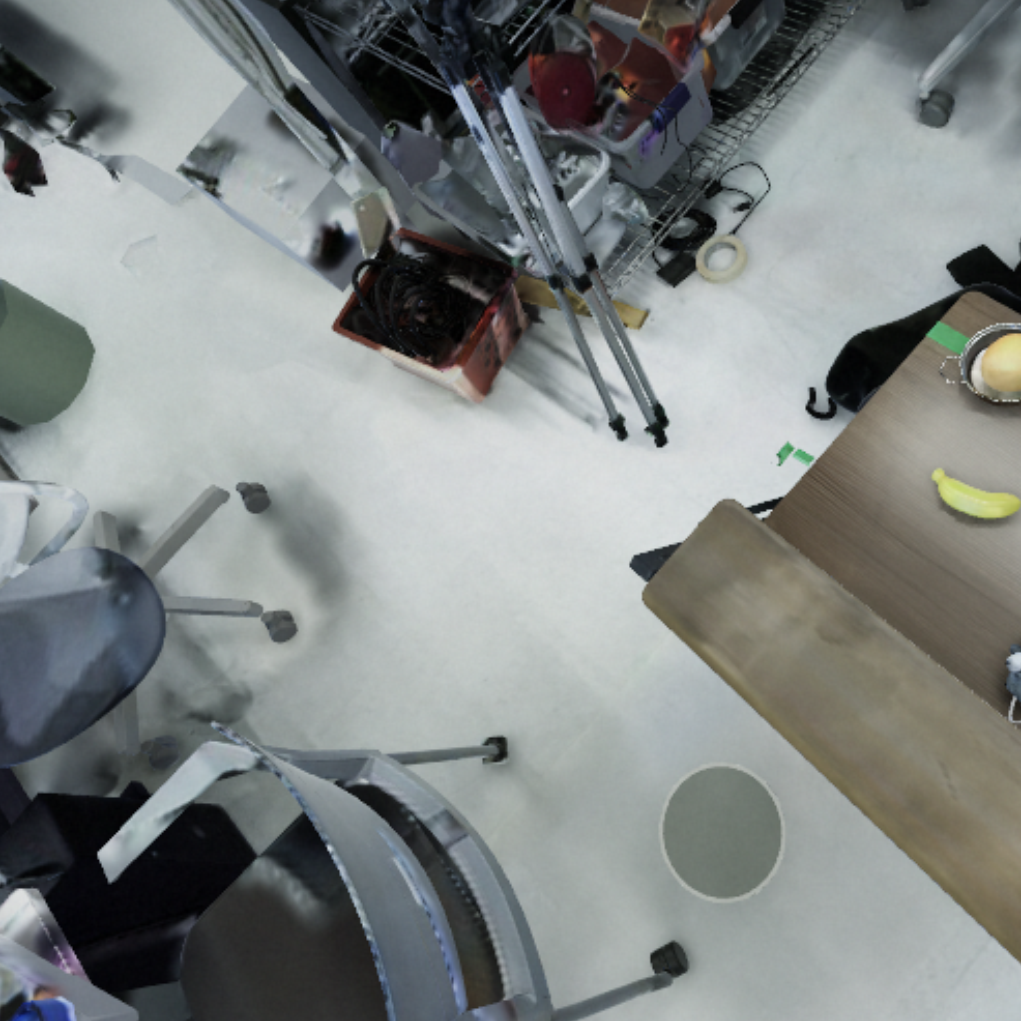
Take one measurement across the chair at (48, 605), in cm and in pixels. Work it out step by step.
Physical size ≈ 56.4 cm
Edges: (13, 766), (74, 489)
Size in pixels = sqrt((74 - 13)^2 + (766 - 489)^2) = 284 px
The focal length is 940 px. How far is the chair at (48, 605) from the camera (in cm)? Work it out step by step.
Distance = focal length * physical size / size in pixels = 940 * 56.4 / 284 = 186.7 cm
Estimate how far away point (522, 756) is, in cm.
187.8
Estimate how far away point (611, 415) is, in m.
1.990
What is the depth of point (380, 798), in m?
1.423
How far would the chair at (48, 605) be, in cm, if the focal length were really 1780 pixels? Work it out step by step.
Distance = focal length * physical size / size in pixels = 1780 * 56.4 / 284 = 353.5 cm
